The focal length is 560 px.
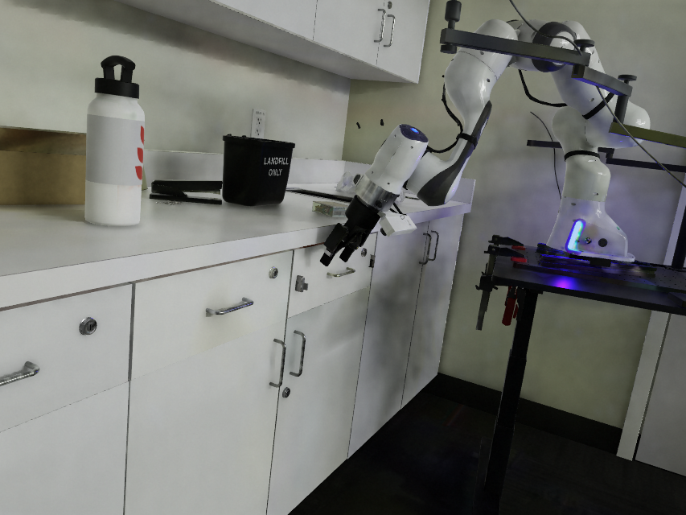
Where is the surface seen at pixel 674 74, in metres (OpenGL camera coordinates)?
(1.138, 0.628, -1.924)

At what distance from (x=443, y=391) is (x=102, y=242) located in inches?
75.55

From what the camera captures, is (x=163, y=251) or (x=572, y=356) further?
(x=572, y=356)

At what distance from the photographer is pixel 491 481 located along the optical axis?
5.457 ft

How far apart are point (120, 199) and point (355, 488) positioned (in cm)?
122.3

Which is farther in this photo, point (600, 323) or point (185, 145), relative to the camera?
point (600, 323)

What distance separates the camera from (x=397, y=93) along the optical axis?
2.403 metres

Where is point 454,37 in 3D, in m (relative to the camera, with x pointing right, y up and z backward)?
(0.189, 0.372, -0.949)

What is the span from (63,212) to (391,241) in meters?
0.924

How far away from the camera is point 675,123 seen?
6.365ft

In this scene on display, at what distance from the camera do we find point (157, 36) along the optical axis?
1.523m

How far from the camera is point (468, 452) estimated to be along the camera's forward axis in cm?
205.0

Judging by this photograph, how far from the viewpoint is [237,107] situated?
1.869 meters

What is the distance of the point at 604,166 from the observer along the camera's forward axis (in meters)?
1.455

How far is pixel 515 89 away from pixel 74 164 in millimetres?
1672

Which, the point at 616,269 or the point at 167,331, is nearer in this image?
the point at 167,331

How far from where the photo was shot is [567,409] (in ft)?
7.329

